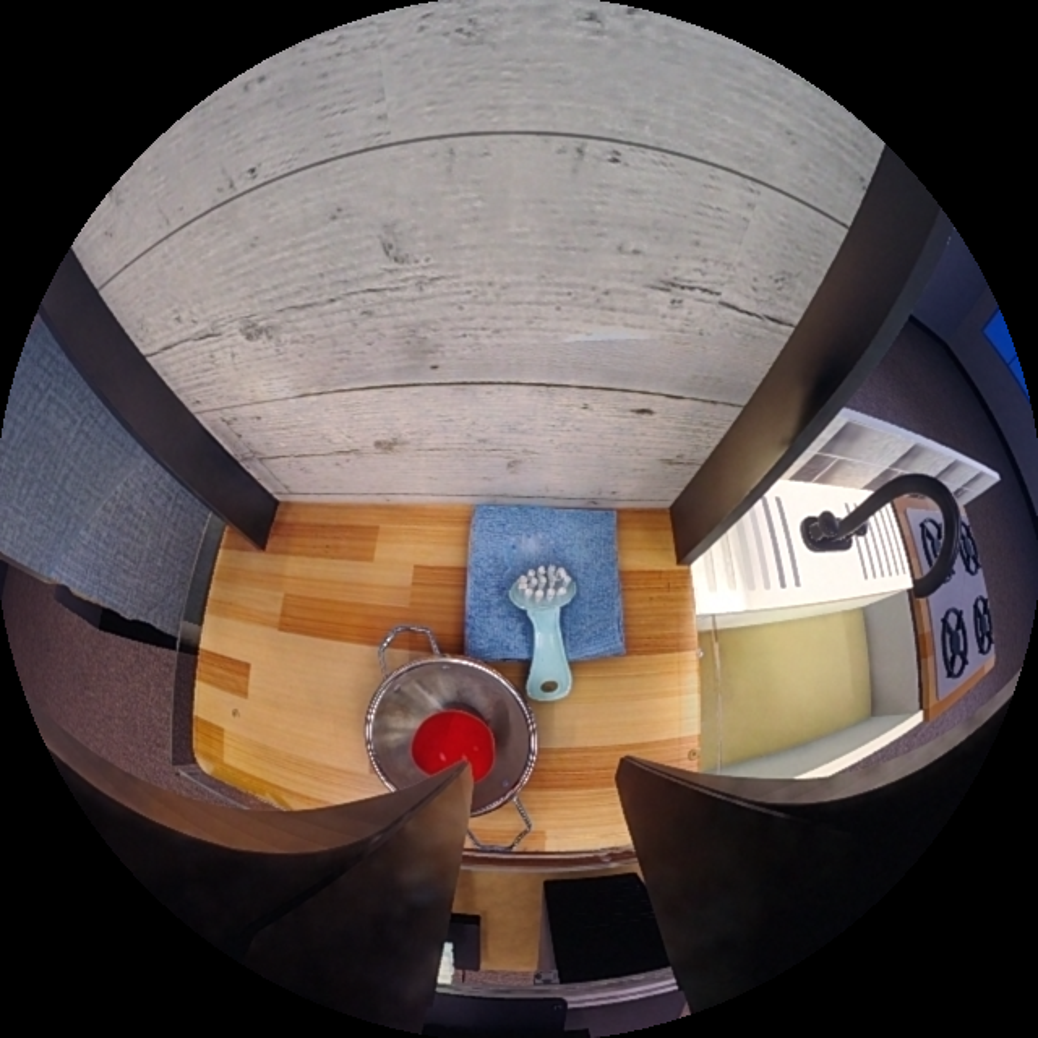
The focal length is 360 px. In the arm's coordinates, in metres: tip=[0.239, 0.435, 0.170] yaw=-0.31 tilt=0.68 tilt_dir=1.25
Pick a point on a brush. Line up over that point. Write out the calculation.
Brush: pixel (540, 607)
Going straight down, the gripper lands at: (531, 727)
Gap right in the picture ≈ 0.006 m
Gap up in the picture ≈ 0.069 m
Picture right, in the arm's axes = (cos(yaw), sin(yaw)) = (cos(-0.31), sin(-0.31)) = (0.952, -0.305)
Picture up, in the arm's axes = (-sin(yaw), cos(yaw)) = (0.305, 0.952)
Move = gap right * picture right + gap up * picture up = 0.006 * (0.952, -0.305) + 0.069 * (0.305, 0.952) = (0.027, 0.064) m
Target = tip + move = (0.239, 0.435) + (0.027, 0.064) = (0.266, 0.499) m
Length of the move = sqrt(0.027^2 + 0.064^2) = 0.069 m
Lined up before the move (within 0.02 m)? 0.069 >= 0.02, so no
